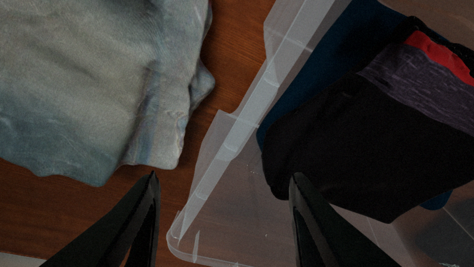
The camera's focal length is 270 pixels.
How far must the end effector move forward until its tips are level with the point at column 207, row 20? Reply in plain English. That'd be 5.7 in.
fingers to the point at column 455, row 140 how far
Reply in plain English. 10.3 in, roughly.
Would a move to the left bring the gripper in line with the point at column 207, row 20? yes
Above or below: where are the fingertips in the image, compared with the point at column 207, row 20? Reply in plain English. In the image, the fingertips are below the point at column 207, row 20.
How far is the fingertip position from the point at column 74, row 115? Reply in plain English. The gap is 7.5 in.
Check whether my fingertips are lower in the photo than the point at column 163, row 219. No.
